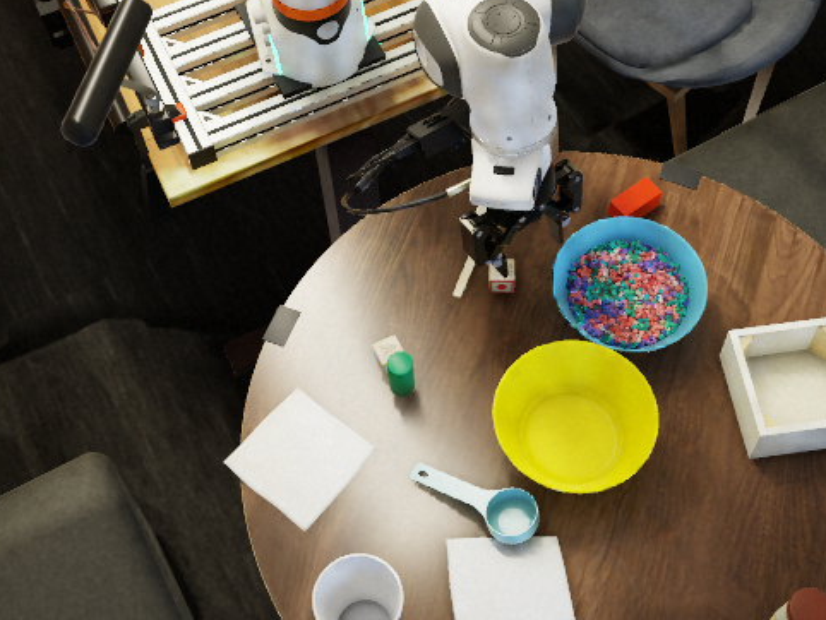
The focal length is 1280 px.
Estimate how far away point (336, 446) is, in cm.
143.0
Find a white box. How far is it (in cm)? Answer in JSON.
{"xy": [825, 401], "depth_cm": 143.9}
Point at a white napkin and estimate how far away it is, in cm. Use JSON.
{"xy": [287, 465], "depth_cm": 141.9}
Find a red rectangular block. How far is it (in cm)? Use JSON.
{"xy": [648, 192], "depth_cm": 157.1}
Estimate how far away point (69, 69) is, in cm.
297.4
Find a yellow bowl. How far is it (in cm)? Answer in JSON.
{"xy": [571, 394], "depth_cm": 145.3}
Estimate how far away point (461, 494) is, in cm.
138.0
